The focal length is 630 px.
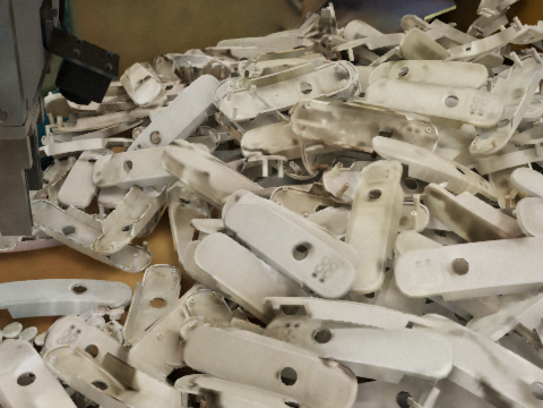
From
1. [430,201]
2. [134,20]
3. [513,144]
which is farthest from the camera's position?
[134,20]

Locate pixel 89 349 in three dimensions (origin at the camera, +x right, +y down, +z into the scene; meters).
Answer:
(-0.102, 0.081, 0.347)

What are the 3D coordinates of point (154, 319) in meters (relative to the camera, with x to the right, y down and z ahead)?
(-0.071, 0.070, 0.377)

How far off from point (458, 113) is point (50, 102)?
0.348 meters

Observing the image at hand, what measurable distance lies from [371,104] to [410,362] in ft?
0.628

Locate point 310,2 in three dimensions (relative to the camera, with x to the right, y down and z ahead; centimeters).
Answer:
(4.1, -21.1, 66.1)

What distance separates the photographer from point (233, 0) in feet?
1.972

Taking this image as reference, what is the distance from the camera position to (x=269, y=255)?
0.336 meters

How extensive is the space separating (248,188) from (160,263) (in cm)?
8.1

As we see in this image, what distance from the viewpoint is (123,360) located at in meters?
0.321

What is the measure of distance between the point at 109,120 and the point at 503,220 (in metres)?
0.337

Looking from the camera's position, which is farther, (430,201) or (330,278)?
(430,201)

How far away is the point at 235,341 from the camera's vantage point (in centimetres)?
31.1

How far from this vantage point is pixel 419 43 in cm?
47.5

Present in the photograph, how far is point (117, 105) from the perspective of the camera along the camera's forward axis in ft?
1.776

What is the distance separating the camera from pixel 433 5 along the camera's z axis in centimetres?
60.3

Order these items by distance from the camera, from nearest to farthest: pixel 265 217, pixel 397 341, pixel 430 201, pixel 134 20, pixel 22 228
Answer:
pixel 397 341
pixel 22 228
pixel 265 217
pixel 430 201
pixel 134 20

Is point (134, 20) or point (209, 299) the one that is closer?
point (209, 299)

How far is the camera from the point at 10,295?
0.364 m

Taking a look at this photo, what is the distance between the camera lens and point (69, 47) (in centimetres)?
29.7

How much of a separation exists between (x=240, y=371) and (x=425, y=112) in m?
0.214

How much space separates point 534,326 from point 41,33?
0.888ft

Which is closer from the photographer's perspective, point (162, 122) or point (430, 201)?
point (430, 201)
